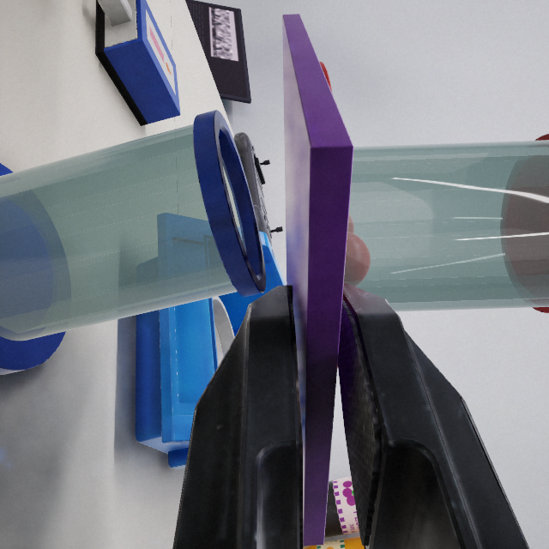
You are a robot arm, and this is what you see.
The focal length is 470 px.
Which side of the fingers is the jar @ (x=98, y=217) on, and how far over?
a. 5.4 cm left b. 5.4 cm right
a. 5.4 cm left
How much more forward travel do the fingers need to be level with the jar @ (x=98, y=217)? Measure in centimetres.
2.1 cm.
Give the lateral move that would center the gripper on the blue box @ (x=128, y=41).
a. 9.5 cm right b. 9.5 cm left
b. 9.5 cm left
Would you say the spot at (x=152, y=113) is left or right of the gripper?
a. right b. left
b. left
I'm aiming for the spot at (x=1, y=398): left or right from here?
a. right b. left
b. left
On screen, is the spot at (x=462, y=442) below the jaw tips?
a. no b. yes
b. yes
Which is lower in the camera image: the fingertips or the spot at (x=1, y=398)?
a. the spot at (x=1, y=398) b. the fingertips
a. the spot at (x=1, y=398)
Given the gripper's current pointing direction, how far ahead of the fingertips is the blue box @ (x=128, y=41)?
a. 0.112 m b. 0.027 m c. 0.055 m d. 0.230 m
d. 0.230 m
